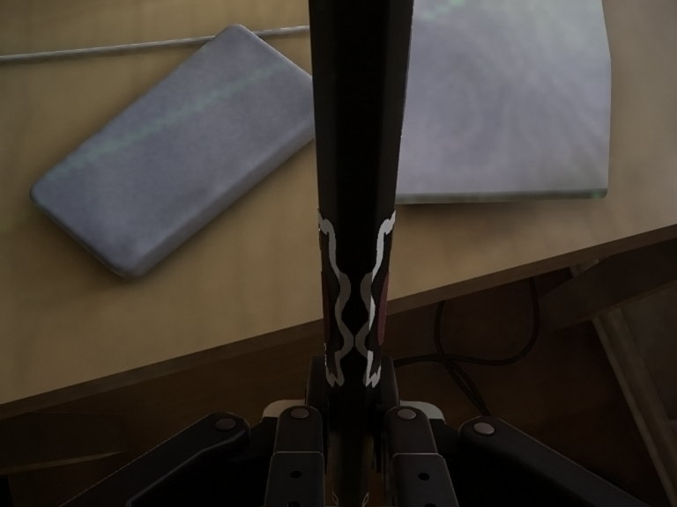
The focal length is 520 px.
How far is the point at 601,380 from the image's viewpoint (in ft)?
3.001

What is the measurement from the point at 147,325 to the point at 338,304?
107mm

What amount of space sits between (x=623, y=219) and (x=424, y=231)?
79 mm

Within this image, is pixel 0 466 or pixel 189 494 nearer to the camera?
pixel 189 494

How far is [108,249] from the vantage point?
0.601 feet

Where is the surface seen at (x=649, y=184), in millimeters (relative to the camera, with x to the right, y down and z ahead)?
(126, -28, 209)

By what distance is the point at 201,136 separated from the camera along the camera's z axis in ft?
0.647

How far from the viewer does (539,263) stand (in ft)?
0.672

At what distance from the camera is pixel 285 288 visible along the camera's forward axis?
195 mm

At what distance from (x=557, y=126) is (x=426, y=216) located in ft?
0.191

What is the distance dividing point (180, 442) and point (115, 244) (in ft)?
0.289

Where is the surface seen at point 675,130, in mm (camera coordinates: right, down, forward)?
(141, -52, 216)

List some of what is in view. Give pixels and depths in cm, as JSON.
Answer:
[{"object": "grey eraser", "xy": [216, 140], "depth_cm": 19.7}, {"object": "white wire", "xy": [199, 40], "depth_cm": 22.6}]

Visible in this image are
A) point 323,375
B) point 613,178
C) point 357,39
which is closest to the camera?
point 357,39

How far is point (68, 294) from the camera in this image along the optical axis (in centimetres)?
19.4

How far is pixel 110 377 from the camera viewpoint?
188 mm

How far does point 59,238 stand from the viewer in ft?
0.659

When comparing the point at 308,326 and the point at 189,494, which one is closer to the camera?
the point at 189,494
